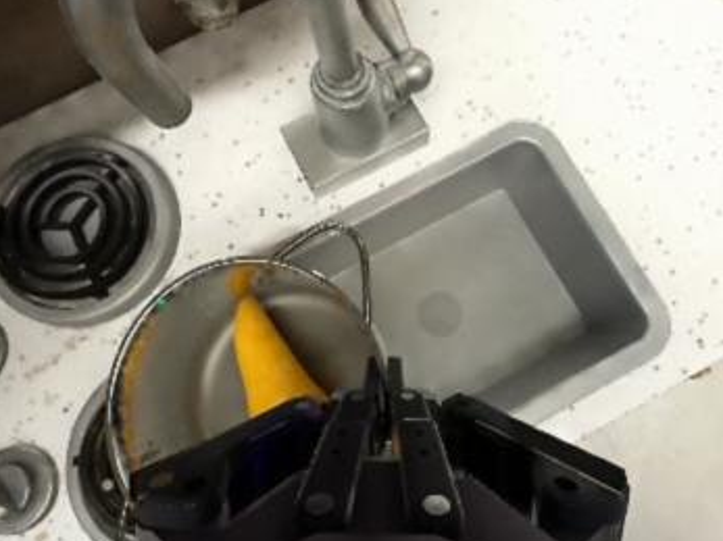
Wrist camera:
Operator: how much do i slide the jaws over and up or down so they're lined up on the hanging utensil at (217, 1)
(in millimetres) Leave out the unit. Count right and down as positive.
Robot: (-97, -194)
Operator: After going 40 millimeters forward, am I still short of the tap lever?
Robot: Yes
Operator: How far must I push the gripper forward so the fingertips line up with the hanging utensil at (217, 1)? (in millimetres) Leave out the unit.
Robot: 88
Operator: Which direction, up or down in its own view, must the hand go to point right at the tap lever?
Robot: up
